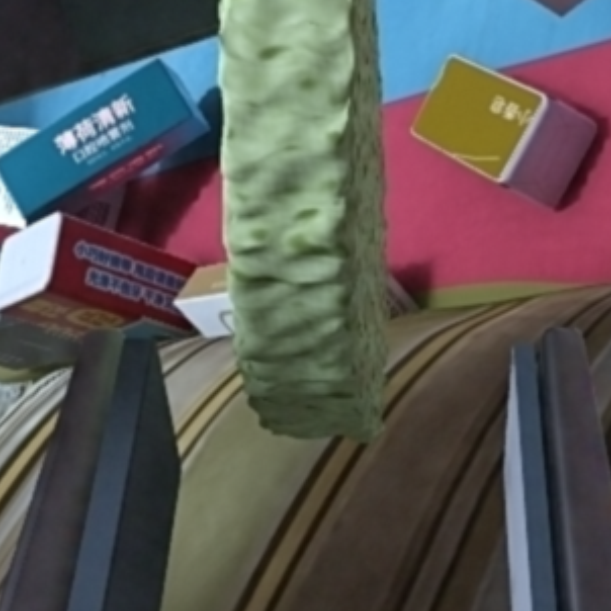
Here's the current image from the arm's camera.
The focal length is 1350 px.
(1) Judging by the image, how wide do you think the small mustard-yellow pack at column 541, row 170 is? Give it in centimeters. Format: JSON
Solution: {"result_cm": 2.6}
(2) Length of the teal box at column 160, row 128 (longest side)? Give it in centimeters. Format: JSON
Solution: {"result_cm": 7.2}
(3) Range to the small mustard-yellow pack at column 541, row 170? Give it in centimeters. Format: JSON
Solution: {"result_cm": 34.5}
